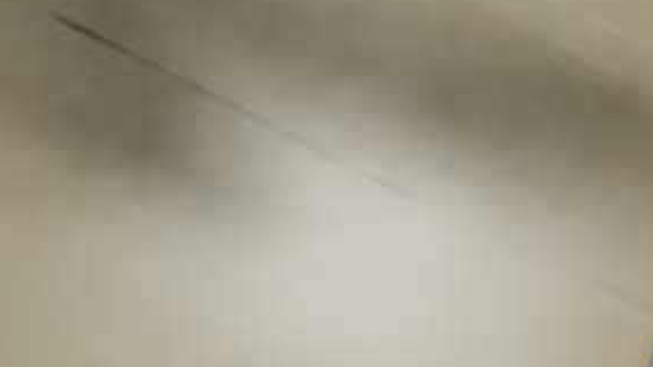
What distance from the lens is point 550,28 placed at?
0.54m

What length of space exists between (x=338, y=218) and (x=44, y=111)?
12.6 cm

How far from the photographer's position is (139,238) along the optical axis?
1.307ft

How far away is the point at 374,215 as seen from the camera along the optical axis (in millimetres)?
448

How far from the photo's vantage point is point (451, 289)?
0.45m

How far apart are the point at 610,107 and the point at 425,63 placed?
0.10 m

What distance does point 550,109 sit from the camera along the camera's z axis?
0.51 meters

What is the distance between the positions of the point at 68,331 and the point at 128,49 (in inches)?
4.84

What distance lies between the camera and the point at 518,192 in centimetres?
48.5

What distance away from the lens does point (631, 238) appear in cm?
50.2

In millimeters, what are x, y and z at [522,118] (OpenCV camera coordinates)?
(91, -30, 504)

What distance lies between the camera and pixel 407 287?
44.0 centimetres

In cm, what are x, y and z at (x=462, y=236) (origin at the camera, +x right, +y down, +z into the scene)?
(5.8, 2.3, 46.2)

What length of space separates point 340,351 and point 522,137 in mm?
148

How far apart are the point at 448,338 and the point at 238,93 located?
5.26 inches

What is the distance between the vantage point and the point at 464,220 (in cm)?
46.6

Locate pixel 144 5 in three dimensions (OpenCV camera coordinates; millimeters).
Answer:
(-76, -74, 442)
